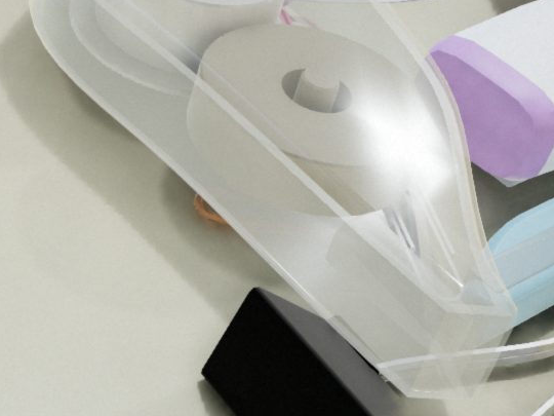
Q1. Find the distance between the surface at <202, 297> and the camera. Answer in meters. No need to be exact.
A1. 0.18 meters.

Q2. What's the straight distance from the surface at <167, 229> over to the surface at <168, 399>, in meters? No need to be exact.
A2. 0.03 meters.

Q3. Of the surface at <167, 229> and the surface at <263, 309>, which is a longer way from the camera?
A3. The surface at <167, 229>.

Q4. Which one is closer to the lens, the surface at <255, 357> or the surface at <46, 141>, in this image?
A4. The surface at <255, 357>.

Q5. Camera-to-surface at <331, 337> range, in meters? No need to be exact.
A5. 0.17 meters.

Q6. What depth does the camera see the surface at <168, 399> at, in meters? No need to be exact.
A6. 0.16 meters.

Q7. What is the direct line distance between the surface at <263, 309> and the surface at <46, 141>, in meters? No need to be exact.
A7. 0.05 meters.

